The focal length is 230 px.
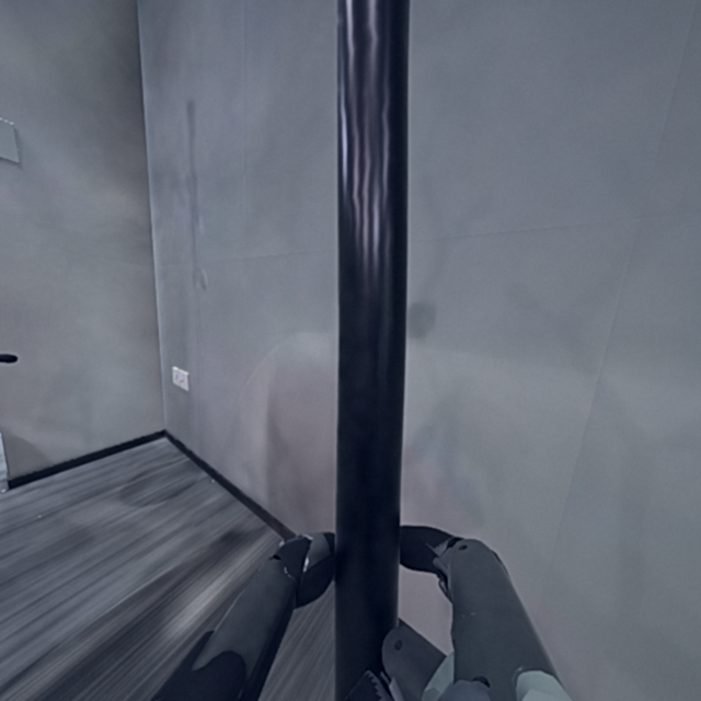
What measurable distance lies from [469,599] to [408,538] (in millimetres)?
36

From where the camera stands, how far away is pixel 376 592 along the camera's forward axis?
0.067 m

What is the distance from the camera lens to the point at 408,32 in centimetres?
6.4

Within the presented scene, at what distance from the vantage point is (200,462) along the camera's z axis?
115.7cm

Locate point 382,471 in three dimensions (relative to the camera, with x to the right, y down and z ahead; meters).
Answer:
(0.009, 0.034, 0.065)

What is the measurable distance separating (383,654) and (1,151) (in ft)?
5.504

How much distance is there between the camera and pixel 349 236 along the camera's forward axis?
0.064 meters

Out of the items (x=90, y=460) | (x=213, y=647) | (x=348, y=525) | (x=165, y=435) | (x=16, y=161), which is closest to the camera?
(x=213, y=647)

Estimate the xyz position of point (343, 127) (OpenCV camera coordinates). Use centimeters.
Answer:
(-0.2, -6.2, 6.5)

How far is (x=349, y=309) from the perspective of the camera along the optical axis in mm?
65

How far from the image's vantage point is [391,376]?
64 mm

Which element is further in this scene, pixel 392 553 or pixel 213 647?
pixel 392 553

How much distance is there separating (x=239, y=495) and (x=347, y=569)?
1169 mm

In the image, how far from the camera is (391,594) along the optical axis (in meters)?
0.070

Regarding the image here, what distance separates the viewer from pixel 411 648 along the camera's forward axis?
0.191 ft

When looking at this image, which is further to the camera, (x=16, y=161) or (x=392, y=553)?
(x=16, y=161)

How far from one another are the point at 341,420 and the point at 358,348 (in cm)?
2.3
